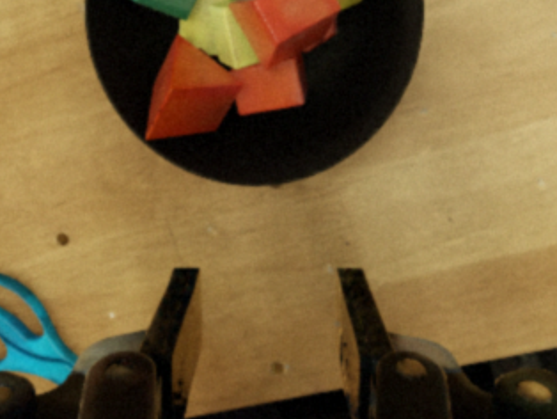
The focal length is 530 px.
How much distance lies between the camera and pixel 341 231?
354 millimetres

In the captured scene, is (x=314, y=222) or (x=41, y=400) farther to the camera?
(x=314, y=222)

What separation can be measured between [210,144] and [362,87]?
9.4 centimetres

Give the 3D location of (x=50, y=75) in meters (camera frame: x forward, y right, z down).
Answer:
(0.348, -0.154, -0.091)

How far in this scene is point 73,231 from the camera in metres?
0.383

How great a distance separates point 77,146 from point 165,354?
290 millimetres

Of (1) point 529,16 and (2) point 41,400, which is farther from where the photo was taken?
(1) point 529,16

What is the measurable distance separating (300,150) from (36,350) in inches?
9.99

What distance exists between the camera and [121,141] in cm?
35.6

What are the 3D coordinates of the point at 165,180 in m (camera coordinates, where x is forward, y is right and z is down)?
(0.361, -0.076, -0.021)

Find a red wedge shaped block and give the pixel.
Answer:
[196,94]

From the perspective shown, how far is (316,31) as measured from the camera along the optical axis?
26.2 centimetres

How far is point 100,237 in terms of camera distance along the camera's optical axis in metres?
0.382

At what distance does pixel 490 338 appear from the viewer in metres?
0.363

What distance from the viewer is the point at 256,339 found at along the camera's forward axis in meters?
0.389

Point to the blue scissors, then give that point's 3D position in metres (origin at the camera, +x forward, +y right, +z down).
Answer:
(52, 363), at (0.410, -0.164, 0.108)

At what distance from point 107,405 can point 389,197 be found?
27.3 centimetres

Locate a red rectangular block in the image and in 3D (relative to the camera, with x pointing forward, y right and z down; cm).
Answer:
(290, 73), at (28.2, 0.6, -7.4)

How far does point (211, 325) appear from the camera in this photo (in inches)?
15.39
